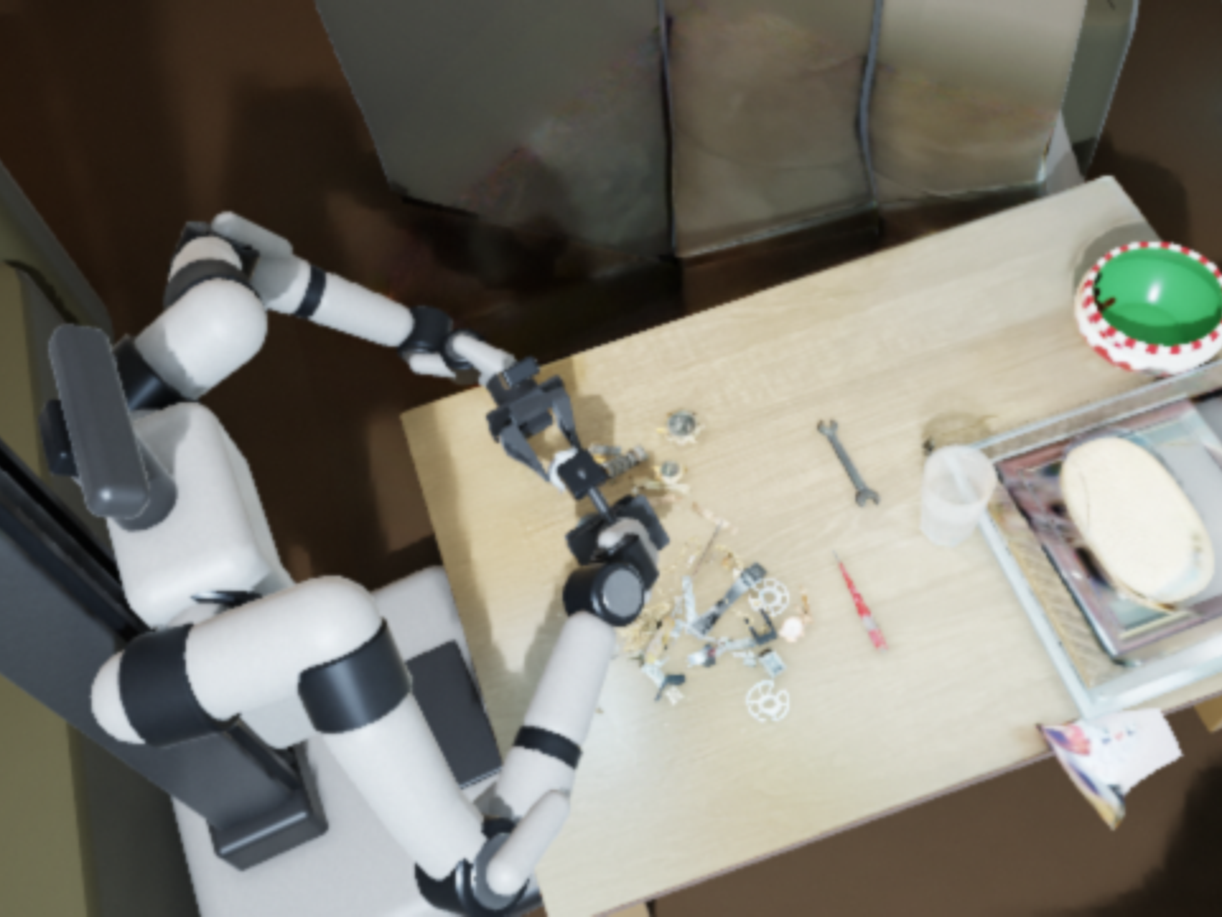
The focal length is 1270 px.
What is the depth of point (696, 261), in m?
2.263
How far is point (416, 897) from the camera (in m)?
1.585
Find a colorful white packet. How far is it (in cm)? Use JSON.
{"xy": [1090, 752], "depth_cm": 134.0}
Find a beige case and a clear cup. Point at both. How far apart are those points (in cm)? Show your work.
Beige case: at (1093, 480), depth ≈ 140.9 cm
Clear cup: at (963, 475), depth ≈ 144.8 cm
Offset in the image plane ≈ 13.2 cm
Depth offset = 144.8 - 140.9 = 3.9 cm
Straight-line distance = √(offset in the image plane² + depth offset²) = √(13.2² + 3.9²) = 13.8 cm
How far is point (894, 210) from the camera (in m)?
2.110
